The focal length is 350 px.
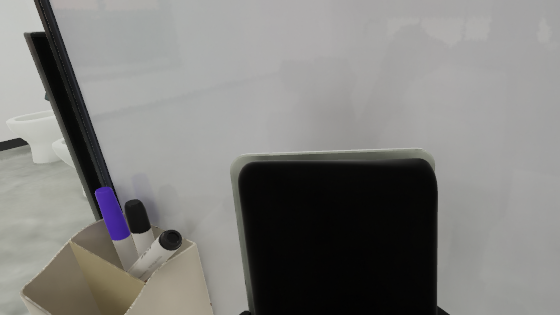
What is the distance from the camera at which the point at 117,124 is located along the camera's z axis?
0.335m

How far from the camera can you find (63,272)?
1.174 feet

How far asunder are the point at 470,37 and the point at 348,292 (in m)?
0.118

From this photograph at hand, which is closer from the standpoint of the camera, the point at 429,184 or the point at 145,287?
the point at 429,184

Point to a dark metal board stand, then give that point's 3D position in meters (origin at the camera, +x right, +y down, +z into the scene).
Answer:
[48, 76], at (-0.191, -0.063, 0.354)

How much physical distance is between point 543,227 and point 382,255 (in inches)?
4.47

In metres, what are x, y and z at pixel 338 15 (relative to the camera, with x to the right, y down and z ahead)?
(0.030, -0.065, 0.175)

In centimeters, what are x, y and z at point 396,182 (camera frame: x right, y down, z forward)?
(2.8, 0.6, 7.9)

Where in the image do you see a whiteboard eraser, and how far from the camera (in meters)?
(361, 217), 0.078 meters

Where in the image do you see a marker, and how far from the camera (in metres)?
(132, 212), 0.329 metres

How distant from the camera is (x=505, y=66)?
135 millimetres

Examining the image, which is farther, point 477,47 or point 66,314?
point 66,314

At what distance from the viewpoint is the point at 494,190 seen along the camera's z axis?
0.149 metres

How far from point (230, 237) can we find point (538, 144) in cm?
22.8

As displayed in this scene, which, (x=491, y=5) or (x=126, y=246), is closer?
(x=491, y=5)

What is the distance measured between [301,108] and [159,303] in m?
0.207

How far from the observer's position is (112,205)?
358 millimetres

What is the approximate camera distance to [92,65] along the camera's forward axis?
12.79 inches

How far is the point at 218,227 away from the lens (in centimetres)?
29.8

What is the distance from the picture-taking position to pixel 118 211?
0.363 metres
